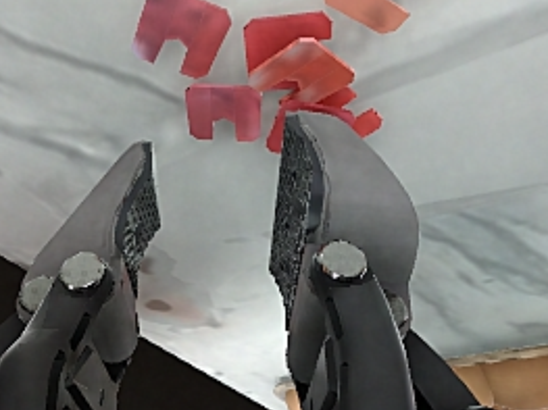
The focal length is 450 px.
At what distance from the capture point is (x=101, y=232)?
0.307ft

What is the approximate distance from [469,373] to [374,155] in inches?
9.47

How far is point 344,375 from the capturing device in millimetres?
70

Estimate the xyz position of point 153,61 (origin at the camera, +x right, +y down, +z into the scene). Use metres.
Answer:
(-0.036, -0.042, 0.122)

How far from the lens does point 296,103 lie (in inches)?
5.23

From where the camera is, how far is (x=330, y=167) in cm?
8.5

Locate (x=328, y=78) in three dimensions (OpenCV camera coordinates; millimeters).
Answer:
(13, -36, 126)

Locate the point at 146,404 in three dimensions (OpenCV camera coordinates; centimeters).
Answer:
(-37.2, 54.5, 127.1)

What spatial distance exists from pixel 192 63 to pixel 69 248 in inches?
2.48

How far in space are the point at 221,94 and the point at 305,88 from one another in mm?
24

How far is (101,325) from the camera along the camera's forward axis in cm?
8.6

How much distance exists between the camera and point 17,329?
0.083 m

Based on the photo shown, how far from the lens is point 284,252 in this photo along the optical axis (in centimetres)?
12.1

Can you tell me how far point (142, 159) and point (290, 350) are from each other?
5.6 cm

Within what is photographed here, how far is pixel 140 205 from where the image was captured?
104mm

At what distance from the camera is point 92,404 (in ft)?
0.253
